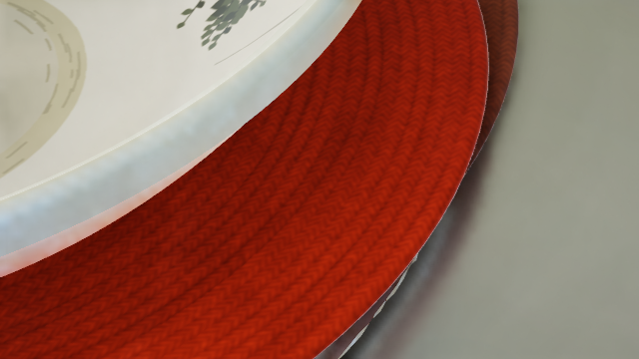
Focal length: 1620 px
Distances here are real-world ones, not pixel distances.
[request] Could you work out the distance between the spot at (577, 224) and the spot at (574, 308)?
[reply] Approx. 32 millimeters
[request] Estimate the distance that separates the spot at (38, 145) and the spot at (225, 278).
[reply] Approx. 82 millimeters
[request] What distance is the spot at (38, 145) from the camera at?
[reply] Approx. 470 millimeters
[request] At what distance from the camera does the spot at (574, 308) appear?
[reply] Approx. 419 millimeters
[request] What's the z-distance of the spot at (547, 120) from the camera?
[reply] Approx. 479 millimeters
